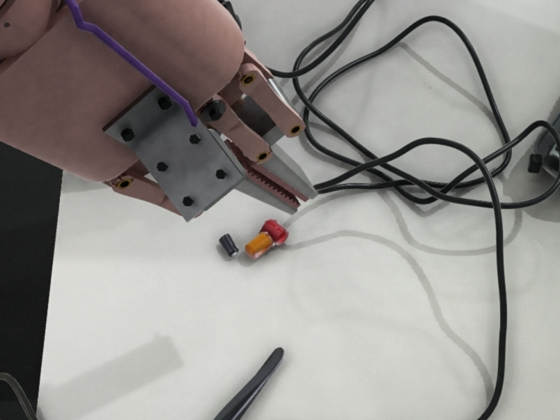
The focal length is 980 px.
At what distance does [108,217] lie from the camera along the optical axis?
0.600 metres

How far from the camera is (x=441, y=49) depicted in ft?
2.196

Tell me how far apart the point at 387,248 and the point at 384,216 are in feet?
0.073

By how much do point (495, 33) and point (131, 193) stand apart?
0.366 m

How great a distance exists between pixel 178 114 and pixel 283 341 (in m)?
0.225

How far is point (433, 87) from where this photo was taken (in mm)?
651

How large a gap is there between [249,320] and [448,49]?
244 mm

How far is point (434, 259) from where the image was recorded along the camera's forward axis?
579 millimetres

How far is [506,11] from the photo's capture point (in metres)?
0.688

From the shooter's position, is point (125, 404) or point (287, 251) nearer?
point (125, 404)

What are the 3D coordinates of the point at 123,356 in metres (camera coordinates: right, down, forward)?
(-0.087, 0.082, 0.549)

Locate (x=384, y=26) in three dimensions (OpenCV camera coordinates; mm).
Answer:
(73, -128, 682)

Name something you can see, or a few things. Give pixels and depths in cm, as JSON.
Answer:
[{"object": "small orange cylinder", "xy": [256, 243], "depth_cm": 57.5}]

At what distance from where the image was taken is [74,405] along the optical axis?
1.750 ft

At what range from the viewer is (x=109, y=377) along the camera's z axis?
542 mm

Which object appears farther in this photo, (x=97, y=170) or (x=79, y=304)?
(x=79, y=304)

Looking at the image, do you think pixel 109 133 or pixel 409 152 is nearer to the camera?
pixel 109 133

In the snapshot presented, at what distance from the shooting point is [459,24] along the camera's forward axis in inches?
26.86
